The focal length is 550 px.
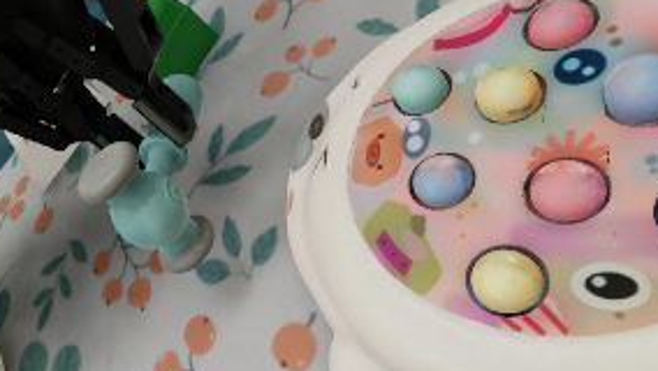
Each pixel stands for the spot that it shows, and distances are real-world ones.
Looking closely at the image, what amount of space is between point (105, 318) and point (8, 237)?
184 mm

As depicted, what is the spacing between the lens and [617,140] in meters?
0.217

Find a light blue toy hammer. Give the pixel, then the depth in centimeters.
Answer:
[110,175], 23.5 centimeters

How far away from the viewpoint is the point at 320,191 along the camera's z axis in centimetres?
26.5

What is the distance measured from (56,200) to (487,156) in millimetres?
371

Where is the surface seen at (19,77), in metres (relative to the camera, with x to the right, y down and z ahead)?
(-0.161, -0.056, 0.253)

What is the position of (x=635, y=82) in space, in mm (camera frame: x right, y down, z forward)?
(93, -34, 208)

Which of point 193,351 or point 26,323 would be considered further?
point 26,323

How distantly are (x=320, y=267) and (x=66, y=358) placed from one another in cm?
22.2

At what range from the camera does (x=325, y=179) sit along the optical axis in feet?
0.870

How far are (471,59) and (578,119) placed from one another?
5.2 centimetres

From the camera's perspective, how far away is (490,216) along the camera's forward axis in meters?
0.223

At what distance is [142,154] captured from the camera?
0.294 m

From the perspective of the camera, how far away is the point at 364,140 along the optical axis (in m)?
0.263

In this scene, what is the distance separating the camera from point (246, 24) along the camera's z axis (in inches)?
16.94

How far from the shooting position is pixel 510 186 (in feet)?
0.737
